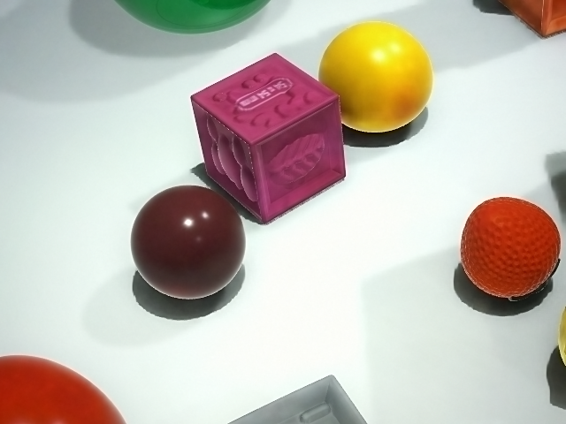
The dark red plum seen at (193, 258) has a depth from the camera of 43 cm.
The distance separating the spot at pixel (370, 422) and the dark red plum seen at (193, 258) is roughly 10 cm.
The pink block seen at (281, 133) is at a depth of 48 cm.
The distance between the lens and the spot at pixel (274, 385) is 42 cm.
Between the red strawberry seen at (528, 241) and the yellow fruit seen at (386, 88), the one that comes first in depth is the red strawberry.
